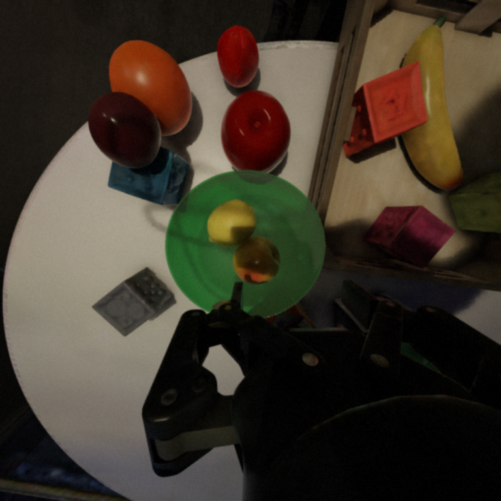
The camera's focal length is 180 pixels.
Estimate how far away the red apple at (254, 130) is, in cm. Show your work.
Actual span ≈ 6.7 cm
Opposite edges: (221, 127), (290, 134)
Span in the image = √((290 − 221)² + (134 − 127)²) = 69 px
Distance from the camera = focal length × actual span ÷ span in the image = 180 × 6.7 ÷ 69 = 17.5 cm
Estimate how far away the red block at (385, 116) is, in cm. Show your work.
Actual span ≈ 5.7 cm
Opposite edges: (370, 80), (394, 137)
Span in the image = √((394 − 370)² + (137 − 80)²) = 62 px
Distance from the camera = focal length × actual span ÷ span in the image = 180 × 5.7 ÷ 62 = 16.5 cm
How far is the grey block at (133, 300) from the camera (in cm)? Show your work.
Actual span ≈ 5.4 cm
Opposite edges: (119, 284), (148, 319)
Span in the image = √((148 − 119)² + (319 − 284)²) = 45 px
Distance from the camera = focal length × actual span ÷ span in the image = 180 × 5.4 ÷ 45 = 21.6 cm
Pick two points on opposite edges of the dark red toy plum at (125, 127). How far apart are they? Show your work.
Actual span ≈ 5.2 cm
Opposite edges: (102, 151), (147, 106)
Span in the image = √((147 − 102)² + (151 − 106)²) = 64 px
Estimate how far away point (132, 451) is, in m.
0.343
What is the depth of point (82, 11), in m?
1.005
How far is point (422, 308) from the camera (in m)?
0.104
